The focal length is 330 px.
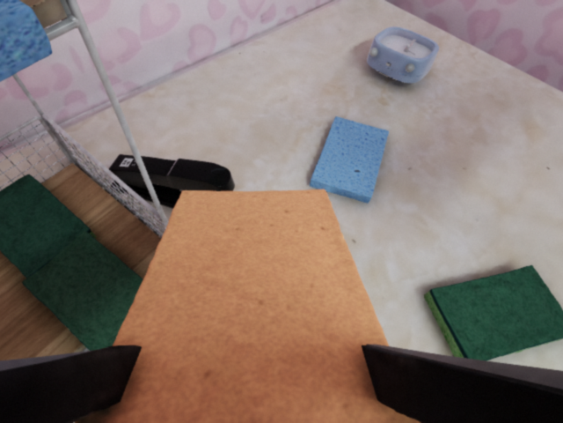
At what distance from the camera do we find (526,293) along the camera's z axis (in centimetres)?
33.1

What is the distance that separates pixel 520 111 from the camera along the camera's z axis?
0.503 meters

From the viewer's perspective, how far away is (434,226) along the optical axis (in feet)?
1.274

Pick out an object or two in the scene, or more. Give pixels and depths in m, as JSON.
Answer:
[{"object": "white wire shelf", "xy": [65, 26], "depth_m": 0.140}, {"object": "light blue container", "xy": [392, 44], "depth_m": 0.494}, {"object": "green cleaning sponge", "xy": [43, 226], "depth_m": 0.322}, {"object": "blue cleaning sponge", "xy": [353, 154], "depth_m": 0.420}]

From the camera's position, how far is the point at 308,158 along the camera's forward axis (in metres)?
0.432

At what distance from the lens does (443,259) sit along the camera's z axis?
1.201ft

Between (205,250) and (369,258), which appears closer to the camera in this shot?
(205,250)

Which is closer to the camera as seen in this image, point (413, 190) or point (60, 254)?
point (60, 254)

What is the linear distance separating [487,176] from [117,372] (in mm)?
478

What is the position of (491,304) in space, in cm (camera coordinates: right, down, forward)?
(19.9, 8.8, 32.3)

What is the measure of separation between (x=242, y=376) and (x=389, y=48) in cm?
51.8

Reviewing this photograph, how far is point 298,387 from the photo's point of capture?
0.231 ft

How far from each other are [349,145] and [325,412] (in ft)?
1.281

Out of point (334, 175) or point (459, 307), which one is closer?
point (459, 307)

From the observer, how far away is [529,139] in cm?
47.3

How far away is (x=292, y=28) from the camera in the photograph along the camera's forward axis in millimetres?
592

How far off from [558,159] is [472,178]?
13.1 cm

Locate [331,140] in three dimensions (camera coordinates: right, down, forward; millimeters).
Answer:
(64, -92, 430)
